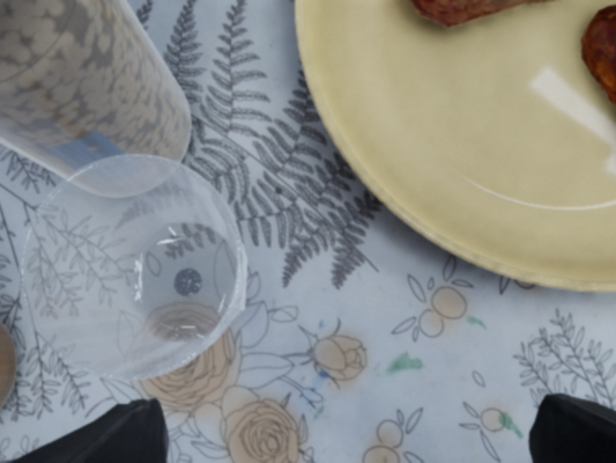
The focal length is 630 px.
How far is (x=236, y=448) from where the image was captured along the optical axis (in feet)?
0.744

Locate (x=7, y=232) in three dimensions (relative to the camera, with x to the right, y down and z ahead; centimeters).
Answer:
(-11.6, 0.0, 24.2)

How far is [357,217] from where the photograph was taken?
0.238 meters

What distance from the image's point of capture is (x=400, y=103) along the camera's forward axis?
0.778 feet

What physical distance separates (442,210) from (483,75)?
2.11 inches

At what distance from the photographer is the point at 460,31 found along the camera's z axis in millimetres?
238

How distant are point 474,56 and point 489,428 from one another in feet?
0.445

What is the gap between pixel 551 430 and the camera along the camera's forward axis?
0.096 metres

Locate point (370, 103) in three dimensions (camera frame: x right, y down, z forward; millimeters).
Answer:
(23, -48, 236)

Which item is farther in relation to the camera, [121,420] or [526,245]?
[526,245]

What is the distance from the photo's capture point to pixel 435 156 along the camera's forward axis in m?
0.234

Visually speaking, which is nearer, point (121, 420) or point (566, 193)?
point (121, 420)

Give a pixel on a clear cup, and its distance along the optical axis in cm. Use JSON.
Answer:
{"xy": [141, 285], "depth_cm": 22.9}

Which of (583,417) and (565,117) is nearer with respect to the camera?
(583,417)

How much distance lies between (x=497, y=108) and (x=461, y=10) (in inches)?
1.46

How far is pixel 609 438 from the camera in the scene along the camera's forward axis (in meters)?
0.080

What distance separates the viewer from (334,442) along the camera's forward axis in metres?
0.226

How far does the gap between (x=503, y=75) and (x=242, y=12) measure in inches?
4.11
